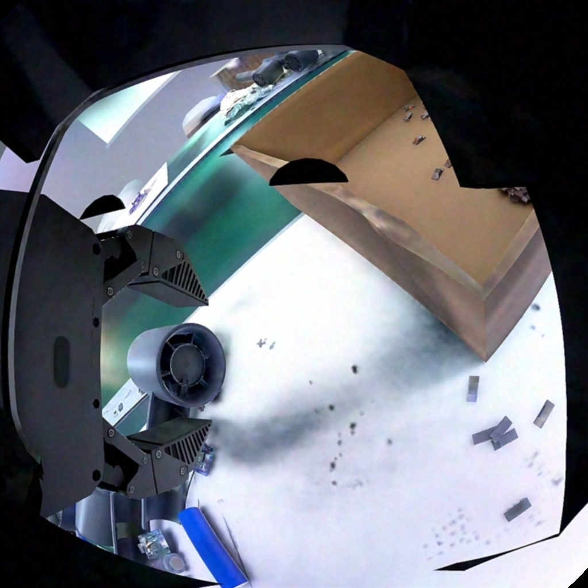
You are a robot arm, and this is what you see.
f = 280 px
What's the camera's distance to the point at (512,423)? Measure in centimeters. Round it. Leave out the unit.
9

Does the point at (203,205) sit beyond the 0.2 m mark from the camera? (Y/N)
Y

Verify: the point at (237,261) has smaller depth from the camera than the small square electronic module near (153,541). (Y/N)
N

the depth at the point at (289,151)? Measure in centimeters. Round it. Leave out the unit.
22

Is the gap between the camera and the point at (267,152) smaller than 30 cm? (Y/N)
Y

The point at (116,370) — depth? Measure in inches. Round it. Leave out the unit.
14

